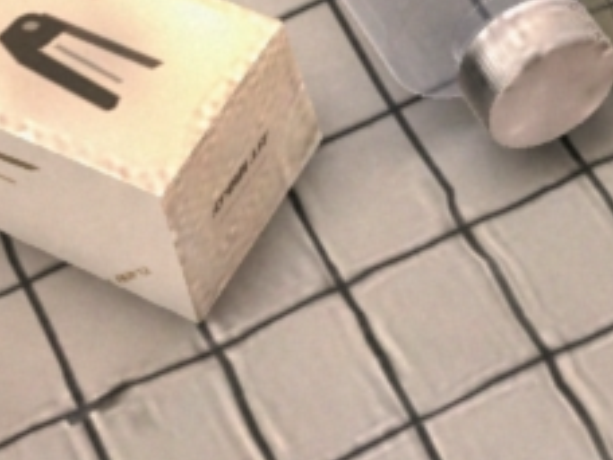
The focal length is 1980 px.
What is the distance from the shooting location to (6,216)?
567mm

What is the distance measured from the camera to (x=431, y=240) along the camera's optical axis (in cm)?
54.9

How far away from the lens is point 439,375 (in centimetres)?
52.6

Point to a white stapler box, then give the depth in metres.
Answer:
(176, 79), 0.522 metres

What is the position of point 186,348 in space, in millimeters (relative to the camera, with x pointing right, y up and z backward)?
(-32, -32, -546)

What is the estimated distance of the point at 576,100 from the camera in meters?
0.54

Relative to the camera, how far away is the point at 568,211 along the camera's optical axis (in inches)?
21.49

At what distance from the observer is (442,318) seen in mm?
535

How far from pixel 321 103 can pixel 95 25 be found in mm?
78

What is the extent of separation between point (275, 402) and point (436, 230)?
6.6 centimetres

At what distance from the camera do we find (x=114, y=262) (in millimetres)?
549

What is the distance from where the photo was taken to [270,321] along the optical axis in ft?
1.79

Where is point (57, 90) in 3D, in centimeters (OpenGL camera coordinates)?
(-6.5, 3.7, -52.8)
